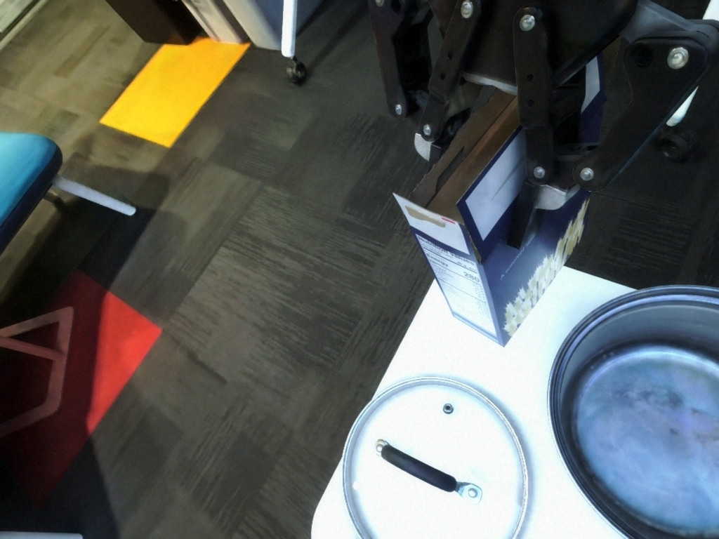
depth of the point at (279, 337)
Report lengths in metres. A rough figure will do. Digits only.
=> 1.3
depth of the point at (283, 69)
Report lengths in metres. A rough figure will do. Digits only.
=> 1.9
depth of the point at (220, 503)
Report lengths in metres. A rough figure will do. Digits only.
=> 1.1
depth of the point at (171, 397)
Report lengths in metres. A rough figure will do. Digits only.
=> 1.3
